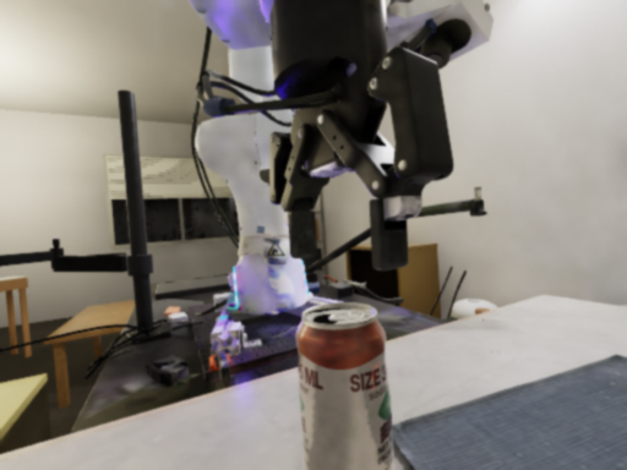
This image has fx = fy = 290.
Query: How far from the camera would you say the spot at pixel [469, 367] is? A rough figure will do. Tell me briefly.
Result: 14 in from the camera.
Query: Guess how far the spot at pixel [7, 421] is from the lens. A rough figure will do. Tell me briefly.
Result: 33 in, roughly.
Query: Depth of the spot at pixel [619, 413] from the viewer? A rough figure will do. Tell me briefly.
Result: Somewhere near 10 in.
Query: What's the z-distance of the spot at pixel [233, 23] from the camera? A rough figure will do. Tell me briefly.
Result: I'd estimate 8 in.
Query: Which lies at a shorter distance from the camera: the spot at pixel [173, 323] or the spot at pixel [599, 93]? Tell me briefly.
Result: The closer one is the spot at pixel [173, 323].
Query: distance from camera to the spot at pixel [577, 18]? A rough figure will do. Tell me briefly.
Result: That's 48 in.
